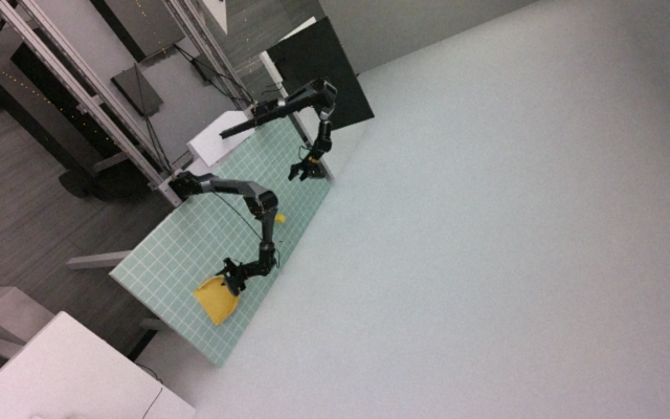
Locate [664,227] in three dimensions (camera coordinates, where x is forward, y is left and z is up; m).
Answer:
(1.041, -0.965, -0.054)

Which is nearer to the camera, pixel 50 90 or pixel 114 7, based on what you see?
pixel 114 7

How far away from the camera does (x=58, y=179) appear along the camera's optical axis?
1725mm

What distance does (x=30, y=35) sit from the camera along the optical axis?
1.089m

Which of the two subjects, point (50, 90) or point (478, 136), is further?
point (478, 136)

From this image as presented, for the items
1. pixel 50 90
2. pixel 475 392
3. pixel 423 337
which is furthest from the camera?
pixel 50 90

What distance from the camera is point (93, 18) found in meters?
1.261

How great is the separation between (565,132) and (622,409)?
119.4 centimetres

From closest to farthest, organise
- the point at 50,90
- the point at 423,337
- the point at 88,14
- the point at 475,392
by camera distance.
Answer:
the point at 475,392, the point at 423,337, the point at 88,14, the point at 50,90

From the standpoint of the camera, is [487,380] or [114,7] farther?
[114,7]

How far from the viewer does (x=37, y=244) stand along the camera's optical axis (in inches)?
64.10

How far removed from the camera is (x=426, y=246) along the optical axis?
1452 millimetres

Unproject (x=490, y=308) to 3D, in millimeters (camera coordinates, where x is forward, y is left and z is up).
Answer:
(1107, -485, -309)

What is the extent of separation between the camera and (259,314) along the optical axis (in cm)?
163.2

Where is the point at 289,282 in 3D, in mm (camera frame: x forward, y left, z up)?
(1712, 220, -351)

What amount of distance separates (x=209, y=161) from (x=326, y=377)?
994 millimetres

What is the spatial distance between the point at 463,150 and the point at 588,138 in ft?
1.798

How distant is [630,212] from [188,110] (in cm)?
167.8

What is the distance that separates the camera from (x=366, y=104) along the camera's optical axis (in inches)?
75.78

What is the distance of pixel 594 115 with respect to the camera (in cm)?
158.1

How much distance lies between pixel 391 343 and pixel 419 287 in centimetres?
23.5

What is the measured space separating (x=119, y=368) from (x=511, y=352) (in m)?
1.216

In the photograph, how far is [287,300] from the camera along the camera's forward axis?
1616 mm
